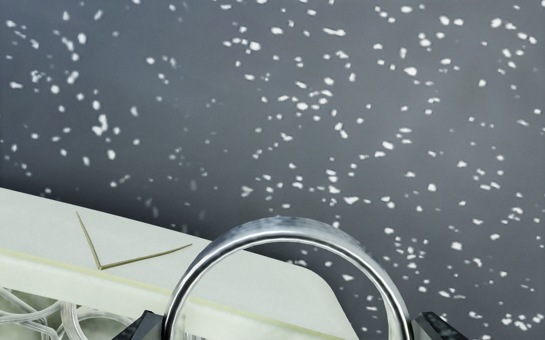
proximity winner the silver spring clip located at (25, 318) vs the spot at (100, 264)	the spot at (100, 264)
the spot at (126, 159) distance from lens	336 millimeters
range to the spot at (13, 52)	325 millimeters
the spot at (100, 264) to the silver spring clip located at (25, 318) straight line	92 millimeters
the spot at (404, 205) depth from viewpoint	343 millimeters
the spot at (443, 269) camera range	349 millimeters
the spot at (316, 88) observed depth	331 millimeters
